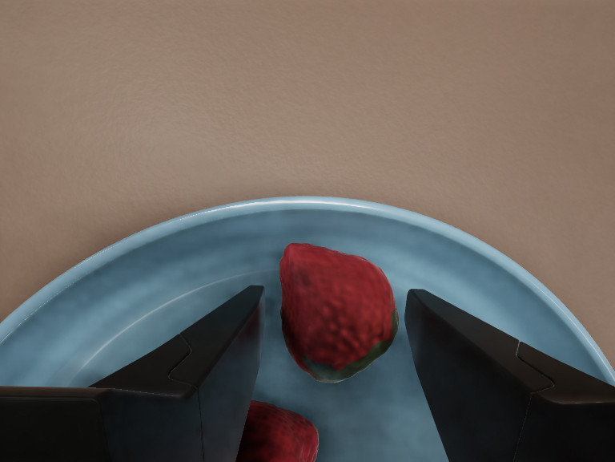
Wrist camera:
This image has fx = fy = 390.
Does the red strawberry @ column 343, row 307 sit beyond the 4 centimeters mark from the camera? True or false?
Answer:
True
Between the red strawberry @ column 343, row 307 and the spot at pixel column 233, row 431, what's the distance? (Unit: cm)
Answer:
3.5
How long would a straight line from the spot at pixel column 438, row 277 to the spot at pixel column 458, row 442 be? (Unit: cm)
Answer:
5.1
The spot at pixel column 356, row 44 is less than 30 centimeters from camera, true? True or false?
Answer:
True
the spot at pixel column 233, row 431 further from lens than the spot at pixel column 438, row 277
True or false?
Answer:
False
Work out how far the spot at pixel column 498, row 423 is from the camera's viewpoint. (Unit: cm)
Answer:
6.6
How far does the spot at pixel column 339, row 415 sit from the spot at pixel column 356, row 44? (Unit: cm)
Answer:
12.4
